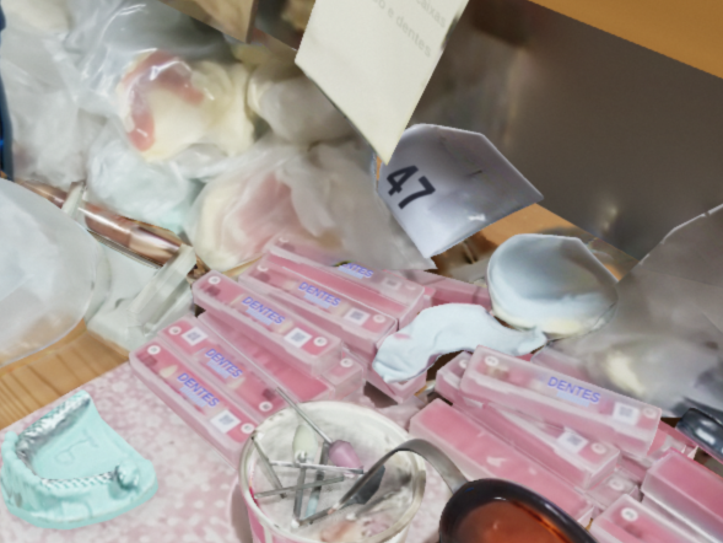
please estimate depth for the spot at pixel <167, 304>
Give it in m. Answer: I'd say 0.561m.
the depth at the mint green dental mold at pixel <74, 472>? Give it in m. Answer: I'd say 0.465m.
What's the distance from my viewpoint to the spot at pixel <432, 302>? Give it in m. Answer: Somewhere near 0.567m.
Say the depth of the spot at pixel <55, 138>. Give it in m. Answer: Approximately 0.630m.
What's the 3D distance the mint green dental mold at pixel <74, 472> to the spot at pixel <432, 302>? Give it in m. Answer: Straight line: 0.219m.
